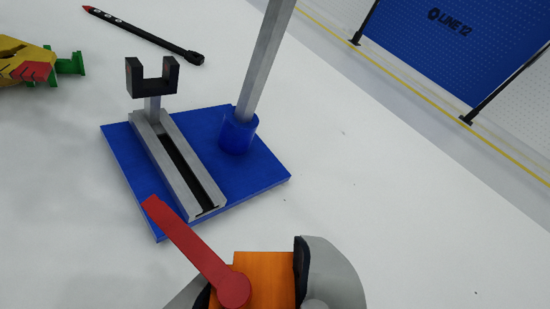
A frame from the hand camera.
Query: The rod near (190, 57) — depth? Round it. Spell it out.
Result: thirty-eight centimetres
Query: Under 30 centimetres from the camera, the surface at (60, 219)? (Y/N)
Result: Y
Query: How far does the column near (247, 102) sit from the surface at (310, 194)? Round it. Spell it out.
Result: thirteen centimetres
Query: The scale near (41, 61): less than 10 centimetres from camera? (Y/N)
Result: N
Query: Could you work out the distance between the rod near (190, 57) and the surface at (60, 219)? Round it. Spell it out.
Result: twenty-seven centimetres
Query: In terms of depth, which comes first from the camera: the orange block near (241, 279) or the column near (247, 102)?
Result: the orange block
